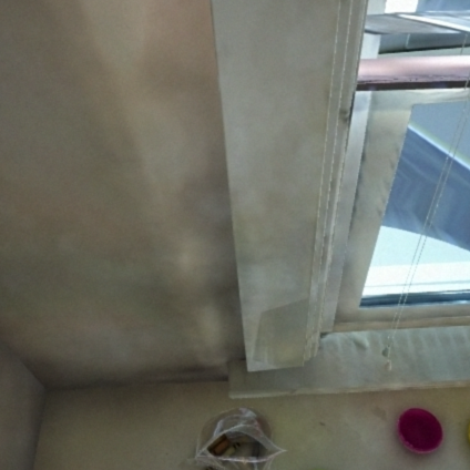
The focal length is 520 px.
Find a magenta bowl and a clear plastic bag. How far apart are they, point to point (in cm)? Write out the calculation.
Magenta bowl: pixel (428, 437), depth ≈ 73.8 cm
Clear plastic bag: pixel (245, 427), depth ≈ 70.1 cm
Offset in the image plane ≈ 26.5 cm
Depth offset = 73.8 - 70.1 = 3.7 cm
Straight-line distance = √(offset in the image plane² + depth offset²) = √(26.5² + 3.7²) = 26.8 cm
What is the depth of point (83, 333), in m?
0.70
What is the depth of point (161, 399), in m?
0.82
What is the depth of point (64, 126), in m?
0.43
